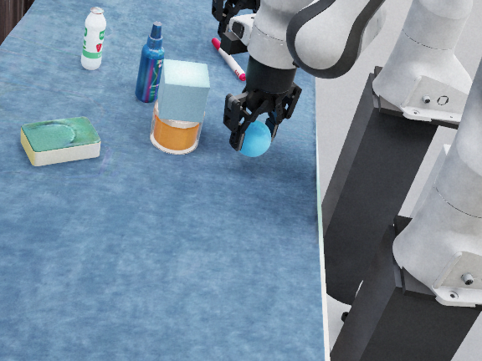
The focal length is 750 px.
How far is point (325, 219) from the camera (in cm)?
176.5
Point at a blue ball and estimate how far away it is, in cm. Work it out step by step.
Location: (262, 138)
Opposite edges: (252, 157), (262, 122)
Apparent size = √((262 − 252)² + (157 − 122)²) = 36 px
Actual size ≈ 5.9 cm
Distance from the camera = focal length × actual size / apparent size = 750 × 5.9 / 36 = 122.9 cm
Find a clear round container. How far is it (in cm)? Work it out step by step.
Location: (189, 142)
Opposite edges: (150, 130), (198, 141)
Apparent size = √((198 − 150)² + (141 − 130)²) = 49 px
Actual size ≈ 8.1 cm
Distance from the camera = focal length × actual size / apparent size = 750 × 8.1 / 49 = 124.0 cm
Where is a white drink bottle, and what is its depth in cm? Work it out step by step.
Location: (92, 40)
Opposite edges: (90, 70), (97, 6)
Apparent size = √((97 − 90)² + (70 − 6)²) = 64 px
Actual size ≈ 11.9 cm
Distance from the camera = focal length × actual size / apparent size = 750 × 11.9 / 64 = 139.5 cm
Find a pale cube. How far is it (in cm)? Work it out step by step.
Location: (177, 83)
Opposite edges: (180, 120), (187, 61)
Apparent size = √((187 − 180)² + (120 − 61)²) = 59 px
Actual size ≈ 9.6 cm
Distance from the camera = focal length × actual size / apparent size = 750 × 9.6 / 59 = 122.0 cm
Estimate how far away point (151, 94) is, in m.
1.328
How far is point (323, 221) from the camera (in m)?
1.779
